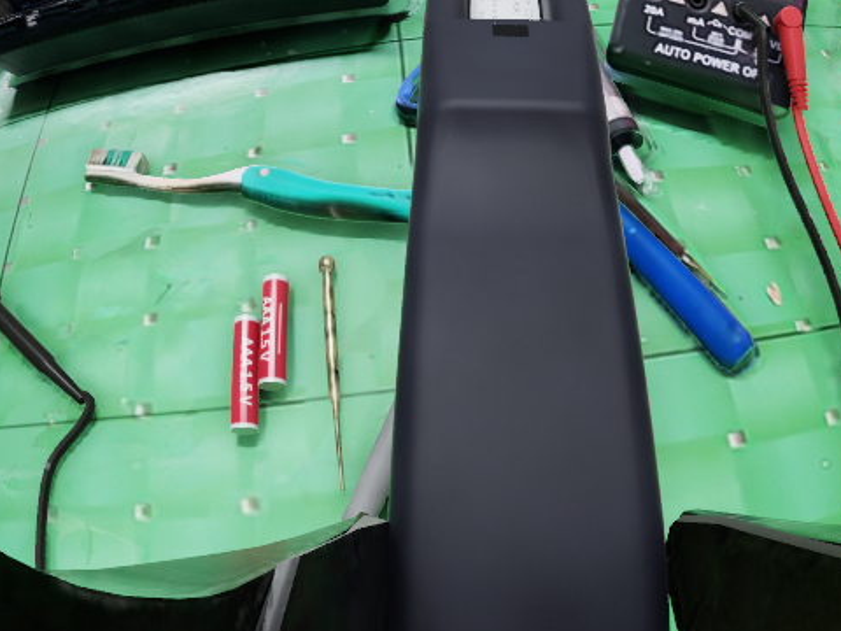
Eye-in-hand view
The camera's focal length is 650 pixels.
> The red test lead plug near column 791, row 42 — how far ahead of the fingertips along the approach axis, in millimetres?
184
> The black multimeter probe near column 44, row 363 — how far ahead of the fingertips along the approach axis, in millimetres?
109
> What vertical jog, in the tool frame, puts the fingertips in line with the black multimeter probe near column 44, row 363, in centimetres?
5 down
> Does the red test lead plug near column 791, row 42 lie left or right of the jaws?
right
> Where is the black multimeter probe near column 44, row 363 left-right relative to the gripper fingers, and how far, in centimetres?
18 left
